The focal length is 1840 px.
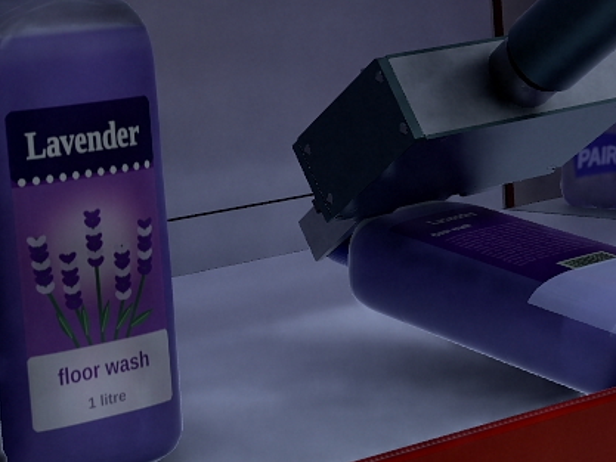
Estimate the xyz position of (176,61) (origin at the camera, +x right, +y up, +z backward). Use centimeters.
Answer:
(-8.7, 11.3, -122.1)

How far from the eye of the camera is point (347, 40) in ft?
4.30

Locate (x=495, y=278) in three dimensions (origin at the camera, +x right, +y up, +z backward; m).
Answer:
(0.085, -0.022, -0.840)

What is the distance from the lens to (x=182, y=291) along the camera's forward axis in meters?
1.18

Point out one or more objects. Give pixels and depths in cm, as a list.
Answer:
- fallen purple cleaner bottle (476, 254): 86.2 cm

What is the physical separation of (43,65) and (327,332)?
33.8 centimetres

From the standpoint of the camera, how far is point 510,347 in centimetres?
83.1

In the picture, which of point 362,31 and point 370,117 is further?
point 362,31

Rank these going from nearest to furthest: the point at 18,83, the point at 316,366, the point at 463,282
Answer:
the point at 18,83, the point at 463,282, the point at 316,366

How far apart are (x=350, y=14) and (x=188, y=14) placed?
0.14 metres

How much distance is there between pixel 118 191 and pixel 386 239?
0.632 ft

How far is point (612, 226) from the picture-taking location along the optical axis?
4.238 feet

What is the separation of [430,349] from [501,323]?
0.12m

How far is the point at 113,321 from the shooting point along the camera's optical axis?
74.7 cm

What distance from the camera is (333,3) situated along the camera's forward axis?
51.15 inches

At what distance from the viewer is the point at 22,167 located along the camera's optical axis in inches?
28.26

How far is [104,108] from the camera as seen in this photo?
73.8cm

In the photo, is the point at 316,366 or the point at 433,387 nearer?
the point at 433,387
